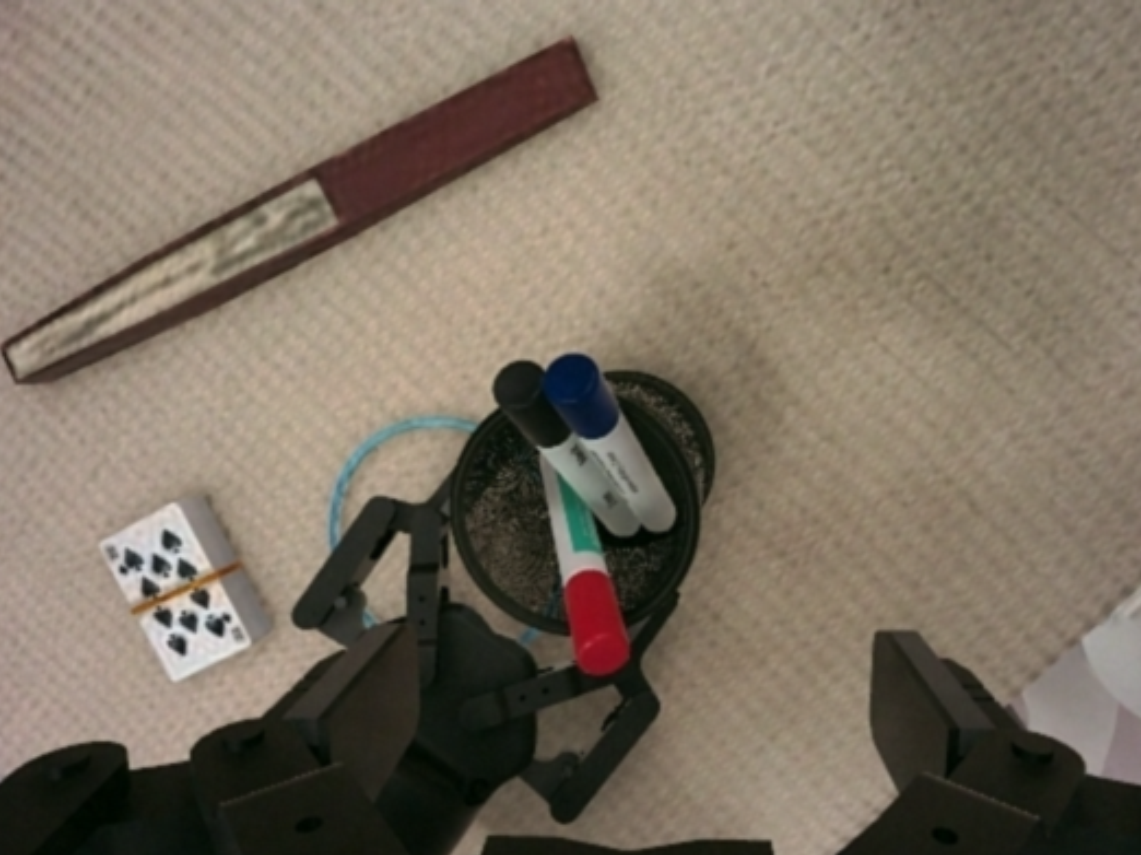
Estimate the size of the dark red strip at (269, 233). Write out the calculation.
Physical size ≈ 32.8 cm
Edges: (11, 371), (585, 67)
Size in the image = √((585 - 11)² + (371 - 67)²) = 650 px
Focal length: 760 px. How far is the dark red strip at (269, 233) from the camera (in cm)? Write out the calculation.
Depth = focal length × physical size / size in the image = 760 × 32.8 / 650 = 38.4 cm
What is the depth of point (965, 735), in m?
0.104
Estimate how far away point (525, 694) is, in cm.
29.2
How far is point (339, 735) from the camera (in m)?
0.109
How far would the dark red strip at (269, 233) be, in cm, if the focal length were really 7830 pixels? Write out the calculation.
Depth = focal length × physical size / size in the image = 7830 × 32.8 / 650 = 395.1 cm
